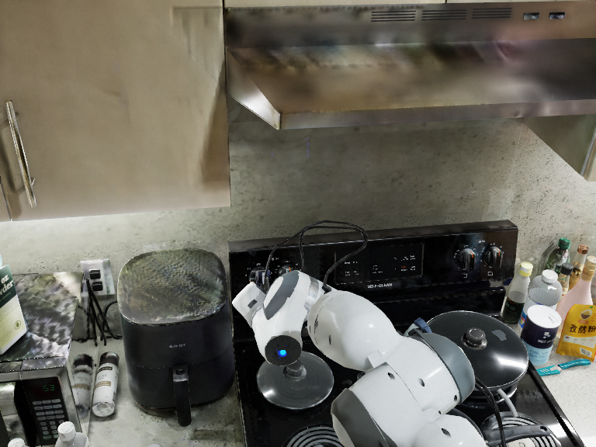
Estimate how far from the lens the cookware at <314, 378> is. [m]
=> 1.56
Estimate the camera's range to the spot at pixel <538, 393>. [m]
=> 1.59
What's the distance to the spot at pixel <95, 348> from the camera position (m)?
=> 1.66
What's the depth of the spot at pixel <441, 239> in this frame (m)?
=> 1.65
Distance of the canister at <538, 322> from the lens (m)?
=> 1.67
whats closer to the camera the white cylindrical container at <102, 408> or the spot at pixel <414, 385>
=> spot at pixel <414, 385>
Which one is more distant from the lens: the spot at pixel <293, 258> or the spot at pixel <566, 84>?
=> spot at pixel <293, 258>
